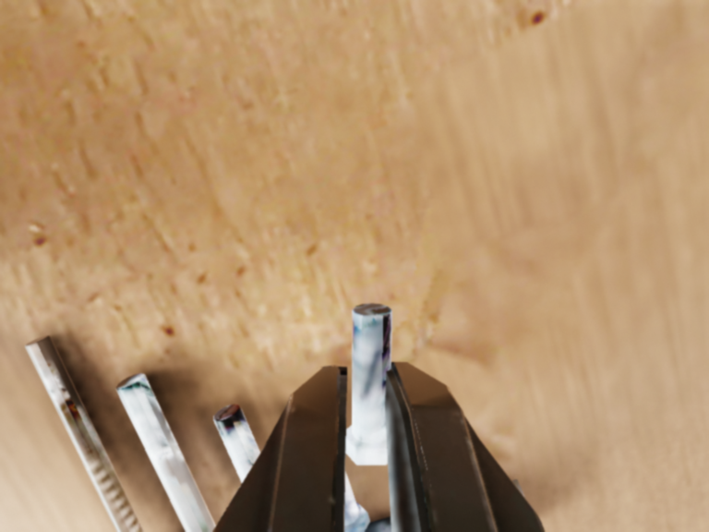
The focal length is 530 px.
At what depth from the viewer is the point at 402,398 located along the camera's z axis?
0.081 metres

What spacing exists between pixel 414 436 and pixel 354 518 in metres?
0.089

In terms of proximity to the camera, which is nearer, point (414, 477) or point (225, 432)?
point (414, 477)

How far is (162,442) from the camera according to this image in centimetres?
13.7

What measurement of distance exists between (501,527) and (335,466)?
0.070 feet

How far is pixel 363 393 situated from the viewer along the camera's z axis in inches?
3.91

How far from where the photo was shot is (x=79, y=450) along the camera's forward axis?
0.139m

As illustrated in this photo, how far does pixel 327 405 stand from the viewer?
0.078 m

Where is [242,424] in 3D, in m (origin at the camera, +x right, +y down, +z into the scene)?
(-0.029, 0.041, 0.137)

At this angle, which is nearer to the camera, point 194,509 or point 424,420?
point 424,420

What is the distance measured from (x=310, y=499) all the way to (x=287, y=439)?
0.010 meters

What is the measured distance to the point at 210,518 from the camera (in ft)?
0.482

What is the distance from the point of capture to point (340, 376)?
0.323 ft

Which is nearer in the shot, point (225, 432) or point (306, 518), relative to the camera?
point (306, 518)

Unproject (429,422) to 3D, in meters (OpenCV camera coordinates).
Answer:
(0.010, 0.021, 0.071)

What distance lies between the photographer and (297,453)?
0.066 meters

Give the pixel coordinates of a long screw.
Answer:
[61,401]

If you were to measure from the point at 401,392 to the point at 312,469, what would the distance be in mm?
24
